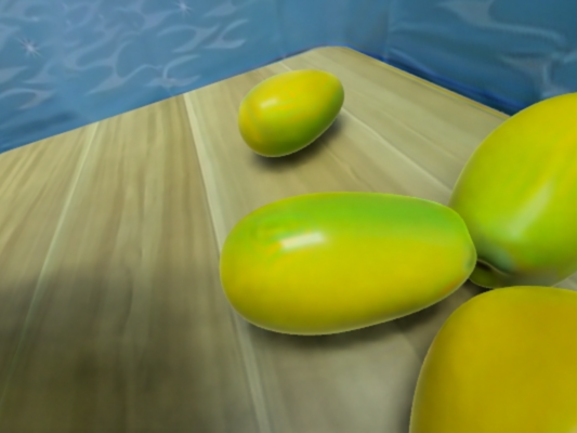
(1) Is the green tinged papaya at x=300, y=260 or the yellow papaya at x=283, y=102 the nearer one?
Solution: the green tinged papaya
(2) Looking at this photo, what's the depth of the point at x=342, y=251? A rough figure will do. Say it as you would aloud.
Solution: four inches
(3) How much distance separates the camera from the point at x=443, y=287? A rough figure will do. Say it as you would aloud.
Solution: four inches
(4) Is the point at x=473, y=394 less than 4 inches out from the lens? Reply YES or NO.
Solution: YES
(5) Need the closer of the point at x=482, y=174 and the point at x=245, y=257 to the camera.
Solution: the point at x=245, y=257
